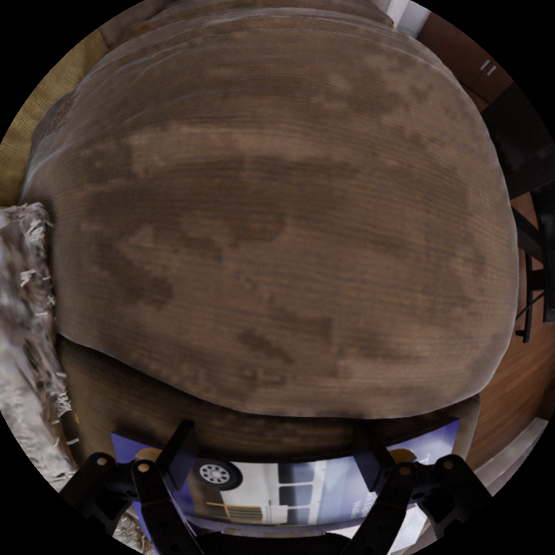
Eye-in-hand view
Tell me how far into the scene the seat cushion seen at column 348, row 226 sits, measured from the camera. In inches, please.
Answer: 3.4 inches
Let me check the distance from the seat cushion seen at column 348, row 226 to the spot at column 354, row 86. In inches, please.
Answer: 4.0 inches
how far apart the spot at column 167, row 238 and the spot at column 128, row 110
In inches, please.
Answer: 5.0 inches
